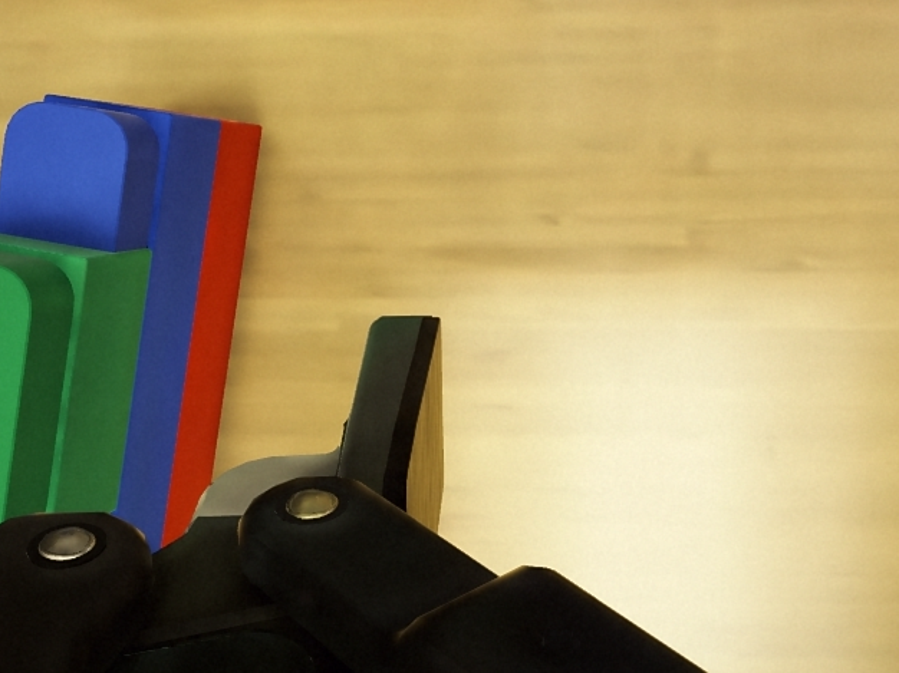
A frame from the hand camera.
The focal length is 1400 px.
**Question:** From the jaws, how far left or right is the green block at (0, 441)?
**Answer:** 5.4 inches to the left

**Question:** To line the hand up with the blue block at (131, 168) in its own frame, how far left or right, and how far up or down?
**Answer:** 4.9 inches to the left, 0.9 inches down

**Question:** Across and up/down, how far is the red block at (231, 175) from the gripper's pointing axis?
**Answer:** 4.6 inches to the left, 1.8 inches down

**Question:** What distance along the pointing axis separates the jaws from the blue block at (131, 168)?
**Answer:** ~5.4 inches

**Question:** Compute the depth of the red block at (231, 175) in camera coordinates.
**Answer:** ~14.8 inches

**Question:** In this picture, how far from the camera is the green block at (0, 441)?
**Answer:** ~10.7 inches

